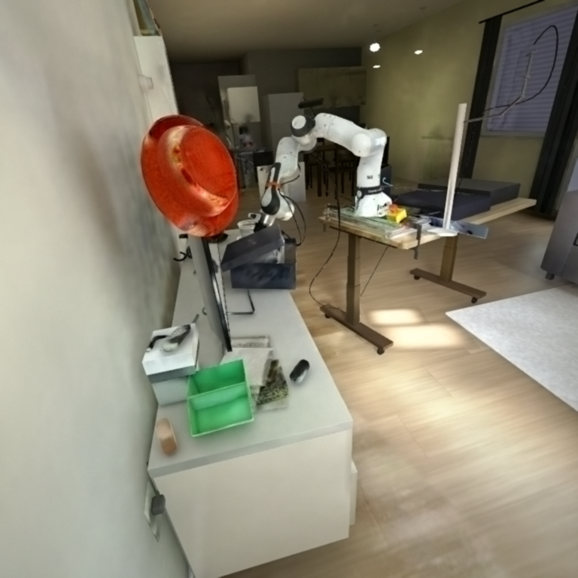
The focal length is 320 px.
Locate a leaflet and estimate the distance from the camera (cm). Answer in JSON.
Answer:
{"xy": [269, 390], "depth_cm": 84.5}

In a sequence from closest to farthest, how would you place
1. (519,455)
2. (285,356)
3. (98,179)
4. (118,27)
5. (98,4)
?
(98,179)
(285,356)
(98,4)
(519,455)
(118,27)

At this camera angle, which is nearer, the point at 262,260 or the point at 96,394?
the point at 96,394

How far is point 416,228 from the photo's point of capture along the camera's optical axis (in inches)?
55.59

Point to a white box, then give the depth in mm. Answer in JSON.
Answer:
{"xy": [158, 365], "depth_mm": 761}

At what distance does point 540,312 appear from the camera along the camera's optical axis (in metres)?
2.121

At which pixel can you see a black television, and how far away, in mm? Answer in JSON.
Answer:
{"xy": [210, 291], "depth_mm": 877}

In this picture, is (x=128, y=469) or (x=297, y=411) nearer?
(x=128, y=469)

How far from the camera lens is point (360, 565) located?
39.46 inches

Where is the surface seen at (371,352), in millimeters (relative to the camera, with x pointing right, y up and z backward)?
(481, -371, -1888)

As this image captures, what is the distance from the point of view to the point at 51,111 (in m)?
0.573

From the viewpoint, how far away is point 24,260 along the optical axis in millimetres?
409

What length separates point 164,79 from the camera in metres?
2.029

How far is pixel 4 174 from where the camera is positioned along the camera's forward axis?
0.400m

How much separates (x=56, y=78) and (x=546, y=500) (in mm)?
1837

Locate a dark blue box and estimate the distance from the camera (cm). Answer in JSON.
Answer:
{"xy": [281, 278], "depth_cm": 132.1}

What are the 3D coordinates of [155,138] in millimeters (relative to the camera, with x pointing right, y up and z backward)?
(-280, 315, -679)

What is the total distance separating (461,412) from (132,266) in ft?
4.896

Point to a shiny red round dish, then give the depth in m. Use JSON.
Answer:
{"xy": [199, 172], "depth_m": 0.667}

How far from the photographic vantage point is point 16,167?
0.429 metres

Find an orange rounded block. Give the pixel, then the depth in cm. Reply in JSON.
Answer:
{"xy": [165, 433], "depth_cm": 67.8}

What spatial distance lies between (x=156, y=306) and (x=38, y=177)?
71.1cm

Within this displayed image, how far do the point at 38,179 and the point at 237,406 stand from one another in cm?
57.5
